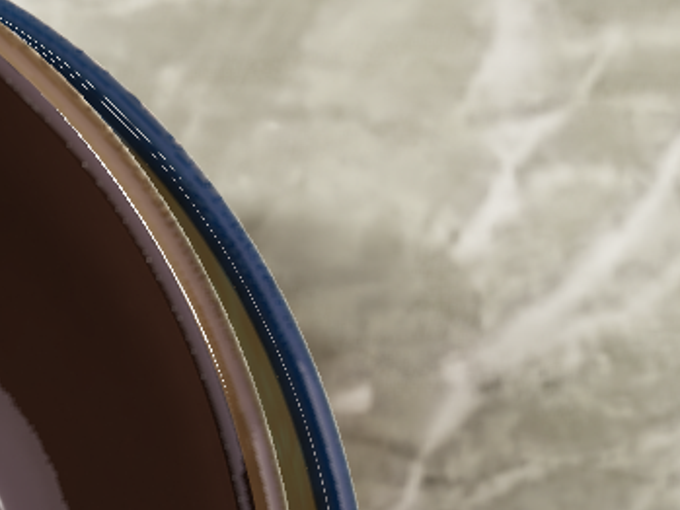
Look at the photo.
How far away does point (515, 267) sit from the point where this was shot?
Options: 5.2 inches | 8.3 inches
8.3 inches
How far does the camera sit from point (581, 222)?
Options: 2.9 inches | 8.3 inches | 1.7 inches | 4.9 inches
8.3 inches
Compute the norm of the vector from point (73, 353) to point (515, 267).
Options: 1.6 inches | 2.9 inches | 0.5 inches | 0.9 inches
2.9 inches
Checking: how far is point (57, 113) from point (628, 269)?
Options: 8.6 inches | 4.4 inches
4.4 inches
Less than 9 inches between the lens and point (67, 294)?
Options: No | Yes
Yes
I wonder if point (57, 113) is further away from the camera than point (417, 507).
Options: No | Yes
No
